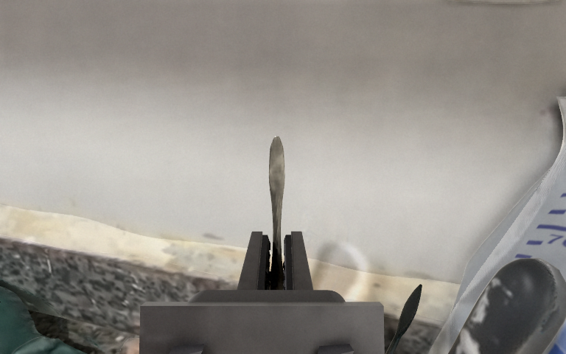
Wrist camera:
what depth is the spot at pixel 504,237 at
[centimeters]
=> That's 23.9 cm.
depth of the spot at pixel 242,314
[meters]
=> I'd estimate 0.047 m.
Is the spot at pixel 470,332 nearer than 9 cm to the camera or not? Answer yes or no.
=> No.
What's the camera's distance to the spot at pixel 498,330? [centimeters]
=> The depth is 14.6 cm.
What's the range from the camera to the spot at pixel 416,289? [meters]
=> About 0.185 m.
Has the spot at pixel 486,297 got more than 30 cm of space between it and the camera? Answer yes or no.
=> No.
